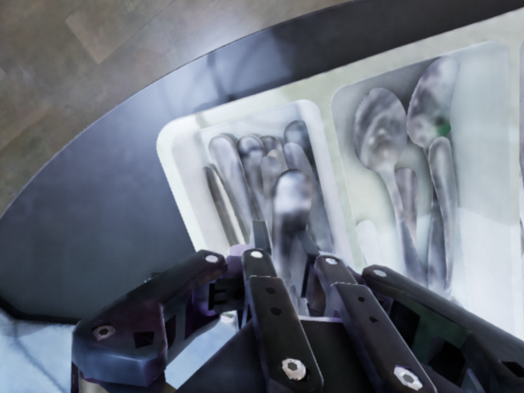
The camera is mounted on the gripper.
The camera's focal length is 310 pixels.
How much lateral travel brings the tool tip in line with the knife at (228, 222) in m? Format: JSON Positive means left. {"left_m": 0.025}
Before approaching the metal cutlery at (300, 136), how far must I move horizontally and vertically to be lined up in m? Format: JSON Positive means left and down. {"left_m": -0.024, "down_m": -0.049}
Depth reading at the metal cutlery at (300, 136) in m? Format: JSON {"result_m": 0.210}
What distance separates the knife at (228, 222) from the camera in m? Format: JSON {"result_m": 0.231}
